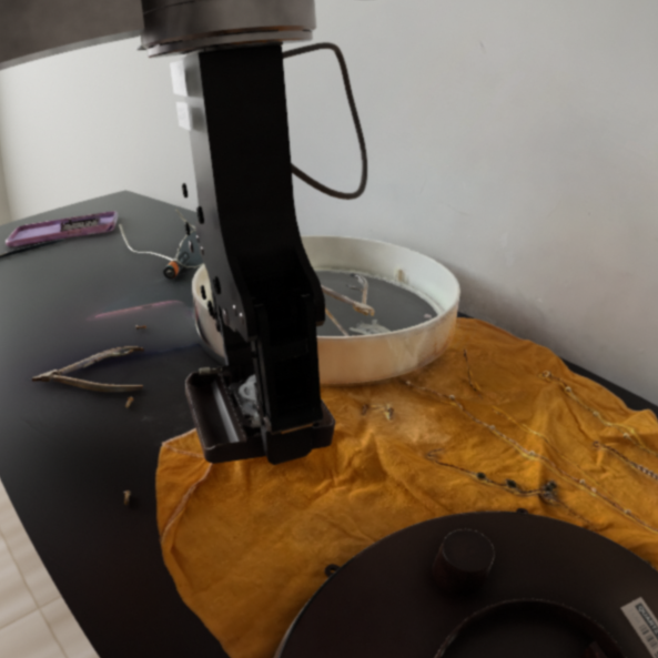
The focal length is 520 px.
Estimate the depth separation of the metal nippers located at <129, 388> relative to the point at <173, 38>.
213 millimeters.
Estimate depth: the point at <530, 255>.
428 millimeters.
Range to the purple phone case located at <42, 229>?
678 millimeters.
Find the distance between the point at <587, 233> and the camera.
Maybe 385 millimeters.
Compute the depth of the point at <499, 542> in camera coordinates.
Looks like 224 millimeters.
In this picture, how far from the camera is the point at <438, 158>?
Depth: 461 millimeters.
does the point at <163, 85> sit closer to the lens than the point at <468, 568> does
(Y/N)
N
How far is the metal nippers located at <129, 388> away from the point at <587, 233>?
They're about 372 millimeters apart.
